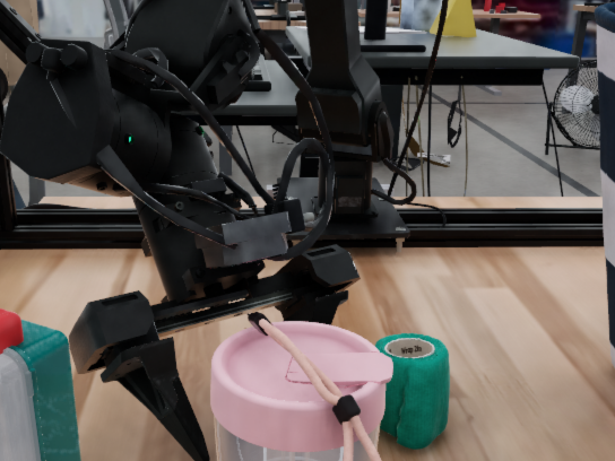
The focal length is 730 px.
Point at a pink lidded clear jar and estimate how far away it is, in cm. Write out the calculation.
Location: (305, 388)
Endpoints: (214, 423), (379, 428)
Size in pixels = √((379 − 214)² + (428 − 423)²) = 165 px
Actual size ≈ 8.2 cm
Depth = focal length × actual size / size in pixels = 730 × 8.2 / 165 = 36.3 cm
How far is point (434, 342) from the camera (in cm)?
46.2
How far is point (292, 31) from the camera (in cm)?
163.4
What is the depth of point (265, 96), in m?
1.291
